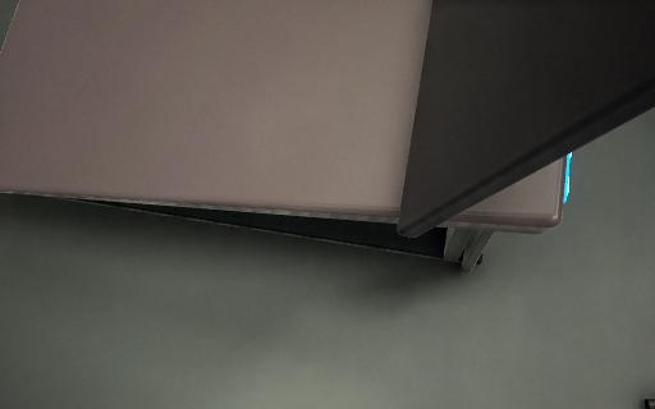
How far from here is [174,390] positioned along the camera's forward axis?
359 mm

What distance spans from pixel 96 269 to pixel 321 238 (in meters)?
0.123

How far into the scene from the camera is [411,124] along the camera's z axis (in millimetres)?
272

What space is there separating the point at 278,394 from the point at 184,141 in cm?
13.8

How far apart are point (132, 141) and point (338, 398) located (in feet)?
0.527

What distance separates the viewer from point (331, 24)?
0.987ft

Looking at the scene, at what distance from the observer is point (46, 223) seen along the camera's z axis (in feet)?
1.283

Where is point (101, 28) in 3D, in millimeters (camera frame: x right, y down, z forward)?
(-111, -87, 347)

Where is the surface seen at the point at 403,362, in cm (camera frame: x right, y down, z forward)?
(3.9, 8.0, 35.7)

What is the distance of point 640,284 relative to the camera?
363mm

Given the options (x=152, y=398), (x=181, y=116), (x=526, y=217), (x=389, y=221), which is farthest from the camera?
(x=152, y=398)

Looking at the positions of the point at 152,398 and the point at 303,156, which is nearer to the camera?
the point at 303,156

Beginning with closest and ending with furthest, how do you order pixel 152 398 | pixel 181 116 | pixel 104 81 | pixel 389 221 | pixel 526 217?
1. pixel 526 217
2. pixel 389 221
3. pixel 181 116
4. pixel 104 81
5. pixel 152 398

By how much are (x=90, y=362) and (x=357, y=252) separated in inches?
5.93

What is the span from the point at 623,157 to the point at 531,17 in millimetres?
234

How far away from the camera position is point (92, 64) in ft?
1.116

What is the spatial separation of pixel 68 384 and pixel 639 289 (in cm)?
29.8

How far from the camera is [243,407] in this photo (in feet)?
1.162

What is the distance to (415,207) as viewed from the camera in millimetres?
236

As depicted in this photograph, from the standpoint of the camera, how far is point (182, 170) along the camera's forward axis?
300mm

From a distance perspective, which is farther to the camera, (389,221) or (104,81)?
(104,81)

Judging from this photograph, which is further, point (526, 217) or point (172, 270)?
point (172, 270)

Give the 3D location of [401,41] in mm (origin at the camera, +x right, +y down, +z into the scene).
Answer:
(30, -66, 286)
